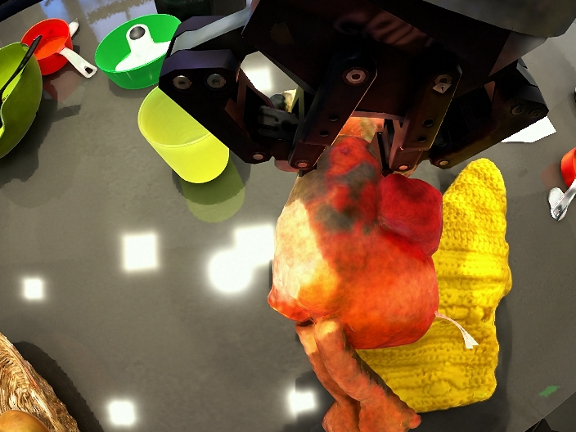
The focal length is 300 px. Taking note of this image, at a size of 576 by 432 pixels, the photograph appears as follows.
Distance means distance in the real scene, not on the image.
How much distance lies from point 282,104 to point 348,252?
97mm

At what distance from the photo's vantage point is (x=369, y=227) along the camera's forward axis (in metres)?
0.122

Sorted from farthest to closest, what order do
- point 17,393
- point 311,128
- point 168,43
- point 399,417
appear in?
point 168,43 → point 17,393 → point 399,417 → point 311,128

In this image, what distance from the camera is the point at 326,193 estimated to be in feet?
0.397

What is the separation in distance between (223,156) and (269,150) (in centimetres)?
16.1

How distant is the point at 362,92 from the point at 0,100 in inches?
18.21

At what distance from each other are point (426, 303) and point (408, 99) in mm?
90

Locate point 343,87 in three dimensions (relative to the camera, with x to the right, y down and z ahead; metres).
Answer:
(0.015, -0.034, 0.074)

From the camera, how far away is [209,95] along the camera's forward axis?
8.2 cm

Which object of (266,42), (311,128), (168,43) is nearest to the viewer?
(266,42)

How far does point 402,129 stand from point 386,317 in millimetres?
74

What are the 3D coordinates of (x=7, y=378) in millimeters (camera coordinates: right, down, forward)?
(-306, 178, 192)

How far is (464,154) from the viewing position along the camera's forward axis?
0.365ft

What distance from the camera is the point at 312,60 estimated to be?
0.074m

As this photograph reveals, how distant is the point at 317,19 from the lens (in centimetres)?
6.1

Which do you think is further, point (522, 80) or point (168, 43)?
point (168, 43)

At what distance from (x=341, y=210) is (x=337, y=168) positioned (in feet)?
0.068

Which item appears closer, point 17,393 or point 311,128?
point 311,128

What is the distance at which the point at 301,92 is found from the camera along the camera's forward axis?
0.105m

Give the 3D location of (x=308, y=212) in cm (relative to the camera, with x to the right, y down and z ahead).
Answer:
(0.8, -0.2, 12.4)

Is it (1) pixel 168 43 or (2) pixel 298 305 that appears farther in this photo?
(1) pixel 168 43

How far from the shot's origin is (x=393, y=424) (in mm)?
115

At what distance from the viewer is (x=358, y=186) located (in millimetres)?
123
